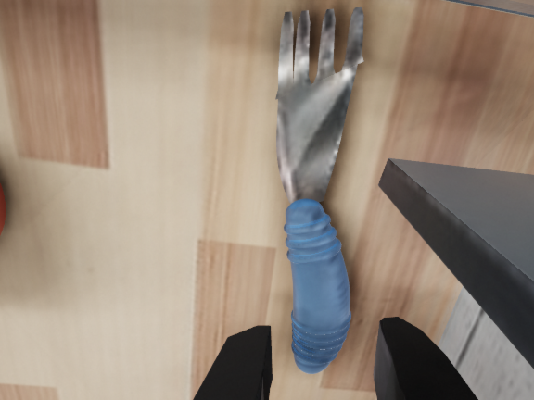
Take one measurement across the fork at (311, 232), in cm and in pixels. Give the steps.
Actual span ≈ 12.7 cm
Endpoints: (305, 372), (322, 19)
Apparent span = √((322 - 305)² + (372 - 19)²) = 353 px
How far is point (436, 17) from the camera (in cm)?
9.3
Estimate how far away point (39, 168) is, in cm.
10.5
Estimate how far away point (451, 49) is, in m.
0.097
